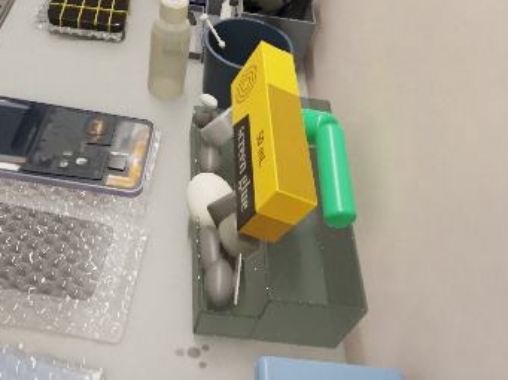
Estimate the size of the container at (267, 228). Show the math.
Actual size: about 19.3 cm
Opposite edges: (267, 43), (281, 342)
Size in pixels = sqrt((281 - 267)^2 + (342 - 43)^2) = 299 px
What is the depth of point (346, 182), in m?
0.31
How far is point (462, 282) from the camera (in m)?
0.21
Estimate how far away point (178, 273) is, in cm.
33.4
